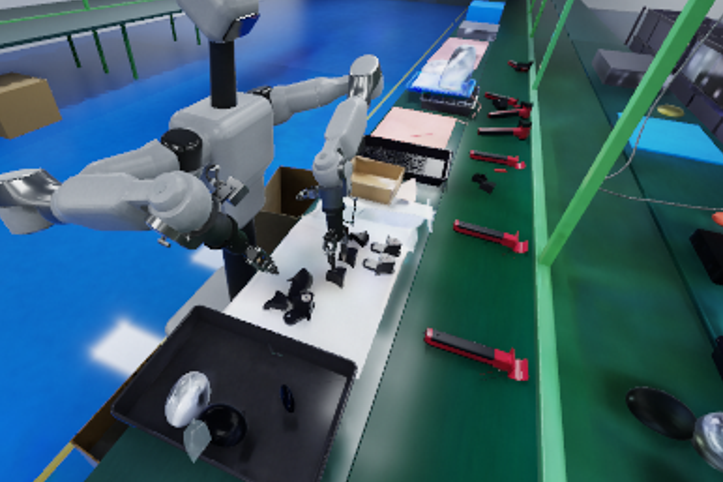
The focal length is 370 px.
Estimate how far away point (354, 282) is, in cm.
113.4
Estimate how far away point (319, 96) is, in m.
1.150
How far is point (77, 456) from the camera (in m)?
1.416
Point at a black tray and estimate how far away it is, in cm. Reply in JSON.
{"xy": [281, 443], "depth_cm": 76.8}
